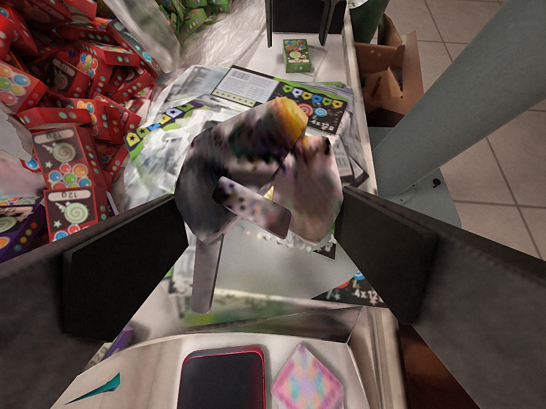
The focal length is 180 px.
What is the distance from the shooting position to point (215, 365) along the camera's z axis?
165 mm

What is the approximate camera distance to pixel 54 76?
0.813 feet

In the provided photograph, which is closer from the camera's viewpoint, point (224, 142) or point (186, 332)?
point (224, 142)

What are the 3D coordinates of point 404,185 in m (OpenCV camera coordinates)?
(0.429, -0.062, 0.571)

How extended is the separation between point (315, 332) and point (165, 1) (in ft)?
1.73

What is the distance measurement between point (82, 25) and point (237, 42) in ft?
0.78

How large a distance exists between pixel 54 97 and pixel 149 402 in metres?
0.38

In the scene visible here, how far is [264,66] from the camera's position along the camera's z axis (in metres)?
0.34

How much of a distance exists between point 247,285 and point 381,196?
2.102 feet

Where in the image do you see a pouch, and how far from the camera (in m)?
(261, 92), 0.260 m

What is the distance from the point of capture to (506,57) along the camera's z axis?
273 mm

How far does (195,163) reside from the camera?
88 mm

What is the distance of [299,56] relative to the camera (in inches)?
12.88

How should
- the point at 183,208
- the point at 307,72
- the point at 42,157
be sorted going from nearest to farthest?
1. the point at 183,208
2. the point at 42,157
3. the point at 307,72

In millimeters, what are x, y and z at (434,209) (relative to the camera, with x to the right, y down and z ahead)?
(590, 17, 644)

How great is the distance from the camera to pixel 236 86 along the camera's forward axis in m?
0.26

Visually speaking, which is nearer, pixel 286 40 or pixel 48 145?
pixel 48 145

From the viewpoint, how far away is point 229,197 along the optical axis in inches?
2.65
